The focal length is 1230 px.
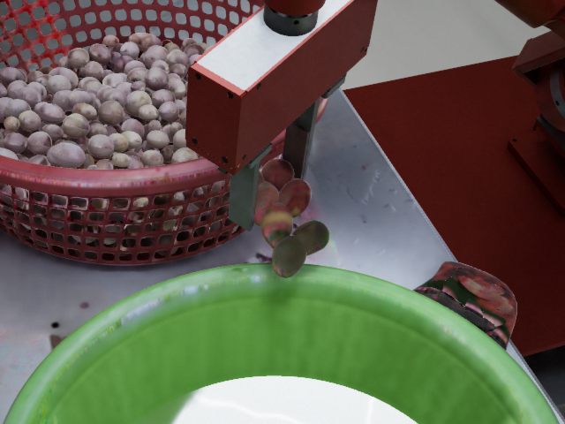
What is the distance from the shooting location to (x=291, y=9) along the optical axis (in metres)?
0.786

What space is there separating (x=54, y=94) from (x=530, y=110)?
912 mm

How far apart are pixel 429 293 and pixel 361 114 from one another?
802 mm

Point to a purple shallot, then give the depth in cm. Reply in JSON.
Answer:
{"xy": [68, 158], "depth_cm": 105.6}

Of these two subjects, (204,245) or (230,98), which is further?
(204,245)

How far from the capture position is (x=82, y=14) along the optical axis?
128.4cm

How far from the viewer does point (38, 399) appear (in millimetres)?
846

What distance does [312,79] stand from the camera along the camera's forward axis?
85.0 cm

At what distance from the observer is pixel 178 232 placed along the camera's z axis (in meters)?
1.079

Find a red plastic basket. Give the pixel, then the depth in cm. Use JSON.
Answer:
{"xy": [97, 189], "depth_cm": 99.0}

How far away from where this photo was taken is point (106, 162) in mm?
1090

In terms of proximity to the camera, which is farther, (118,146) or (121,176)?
(118,146)

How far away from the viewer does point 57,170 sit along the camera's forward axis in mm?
996

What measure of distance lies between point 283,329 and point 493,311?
0.213 m

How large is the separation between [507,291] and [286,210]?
273 millimetres

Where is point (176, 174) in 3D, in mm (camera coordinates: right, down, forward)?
(-86, -30, 997)

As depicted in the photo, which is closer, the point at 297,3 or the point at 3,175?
the point at 297,3

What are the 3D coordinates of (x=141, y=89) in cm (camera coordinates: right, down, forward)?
(-13.3, -11.6, 116.5)

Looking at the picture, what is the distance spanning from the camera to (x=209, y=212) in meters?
1.108
